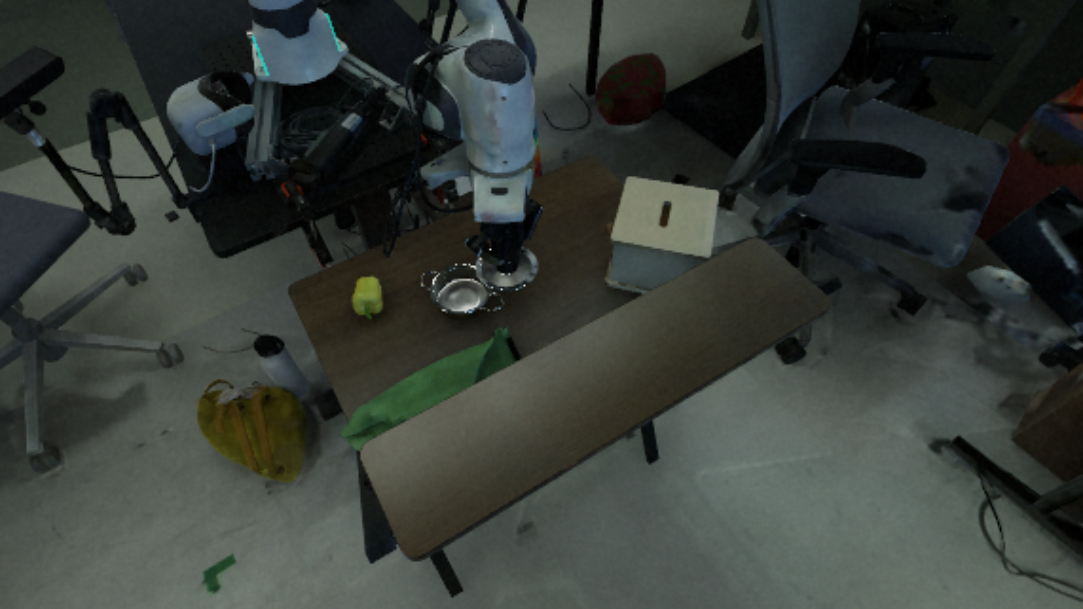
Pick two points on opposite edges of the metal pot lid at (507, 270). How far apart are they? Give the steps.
Actual size ≈ 9.5 cm
Endpoints: (479, 278), (537, 263)
Apparent size = √((537 - 479)² + (278 - 263)²) = 60 px
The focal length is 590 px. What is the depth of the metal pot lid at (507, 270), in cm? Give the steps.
Depth = focal length · actual size / apparent size = 590 · 9.5 / 60 = 93.4 cm
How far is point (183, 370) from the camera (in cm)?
172.6
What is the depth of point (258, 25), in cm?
108.3
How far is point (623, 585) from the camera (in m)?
1.35
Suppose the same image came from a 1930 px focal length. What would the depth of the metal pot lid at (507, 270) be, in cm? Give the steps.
Depth = focal length · actual size / apparent size = 1930 · 9.5 / 60 = 305.6 cm
